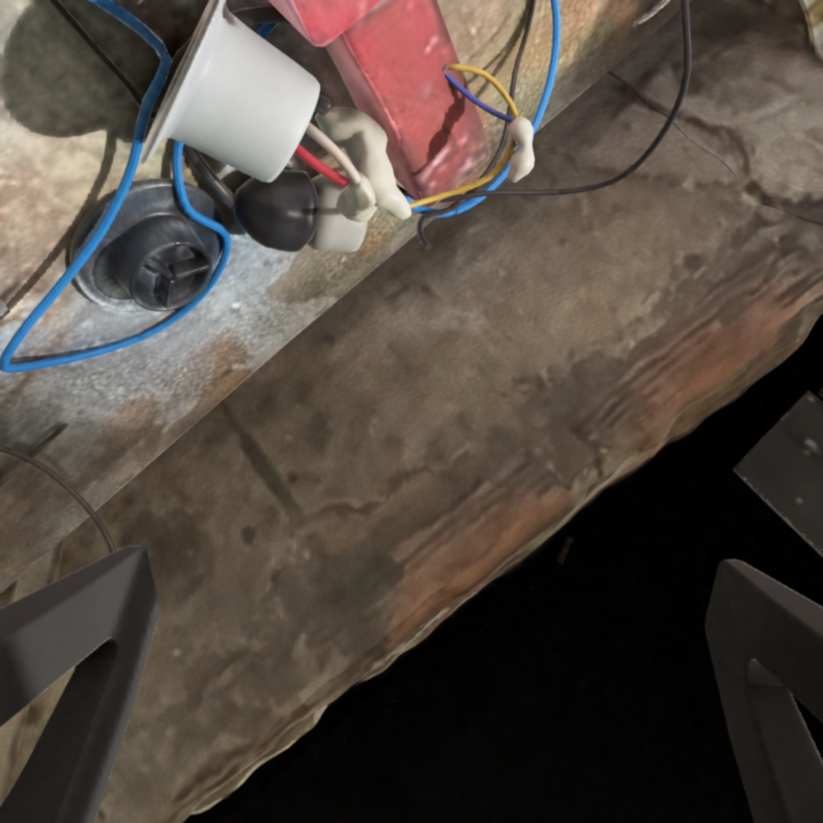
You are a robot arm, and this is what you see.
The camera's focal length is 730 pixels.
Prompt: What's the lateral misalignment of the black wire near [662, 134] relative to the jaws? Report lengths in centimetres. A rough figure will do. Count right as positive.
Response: 9

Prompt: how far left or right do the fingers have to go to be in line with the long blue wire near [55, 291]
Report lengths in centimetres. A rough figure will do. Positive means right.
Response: -15

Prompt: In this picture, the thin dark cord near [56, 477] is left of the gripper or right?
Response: left

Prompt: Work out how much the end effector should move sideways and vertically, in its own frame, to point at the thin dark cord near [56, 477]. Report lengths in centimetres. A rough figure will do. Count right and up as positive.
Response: (-18, -11)

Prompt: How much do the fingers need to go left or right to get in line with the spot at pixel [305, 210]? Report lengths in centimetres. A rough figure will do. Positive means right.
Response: -6

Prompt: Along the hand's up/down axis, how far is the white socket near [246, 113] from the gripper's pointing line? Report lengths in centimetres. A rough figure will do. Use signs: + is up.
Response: 5

